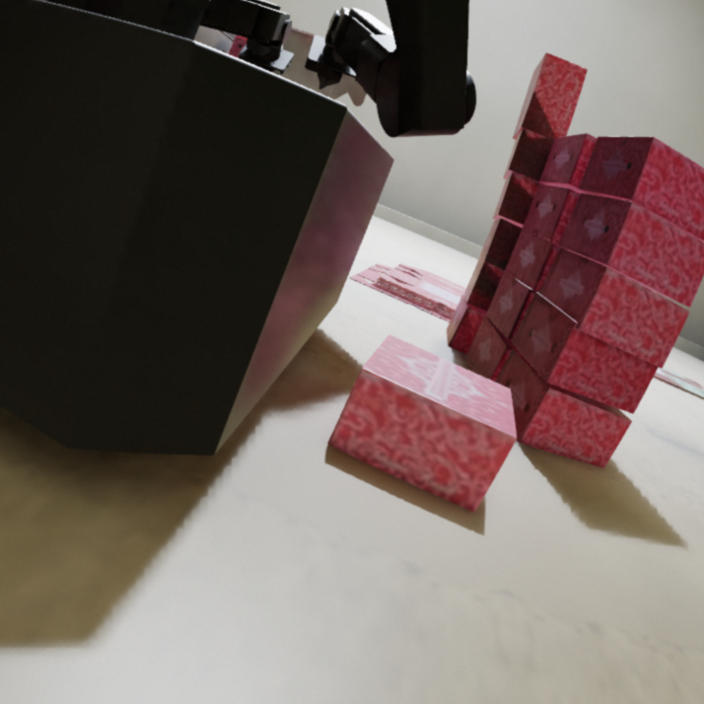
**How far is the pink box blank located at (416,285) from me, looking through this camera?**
Around 52.4 inches.

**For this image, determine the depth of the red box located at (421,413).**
18.6 inches.

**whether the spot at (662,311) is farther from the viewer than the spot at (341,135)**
yep

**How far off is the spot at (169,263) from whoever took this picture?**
About 10.1 inches.

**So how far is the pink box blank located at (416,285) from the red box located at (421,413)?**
I get 35.0 inches.

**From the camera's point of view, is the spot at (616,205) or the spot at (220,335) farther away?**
The spot at (616,205) is farther.

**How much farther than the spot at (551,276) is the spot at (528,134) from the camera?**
6.0 inches, approximately.

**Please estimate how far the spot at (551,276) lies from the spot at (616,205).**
Around 5.7 inches, point to point.

